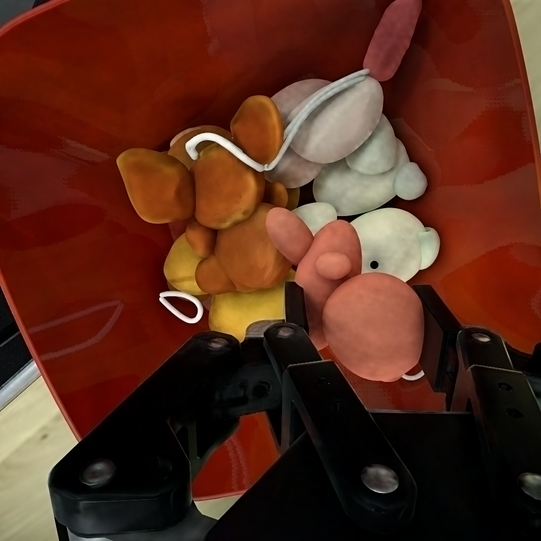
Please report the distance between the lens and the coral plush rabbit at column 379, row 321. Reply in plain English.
Close to 5.7 inches.
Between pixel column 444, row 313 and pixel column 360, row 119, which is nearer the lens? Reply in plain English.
Pixel column 444, row 313, by the look of it.
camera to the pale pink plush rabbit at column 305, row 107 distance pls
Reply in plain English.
Approximately 6.9 inches.
